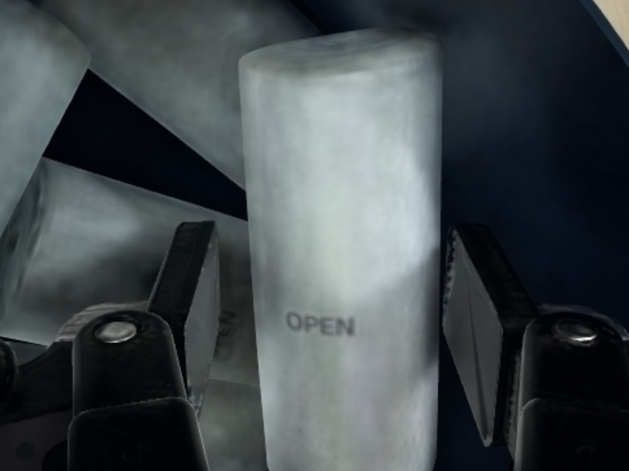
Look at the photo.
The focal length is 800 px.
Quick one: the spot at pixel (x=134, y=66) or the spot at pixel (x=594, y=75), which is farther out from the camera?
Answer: The spot at pixel (x=134, y=66)
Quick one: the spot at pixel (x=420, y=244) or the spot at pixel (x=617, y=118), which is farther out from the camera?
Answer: The spot at pixel (x=420, y=244)
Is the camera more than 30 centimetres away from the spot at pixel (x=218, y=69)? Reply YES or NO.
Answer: NO
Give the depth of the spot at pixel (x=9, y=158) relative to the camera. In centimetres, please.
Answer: 12.3 centimetres
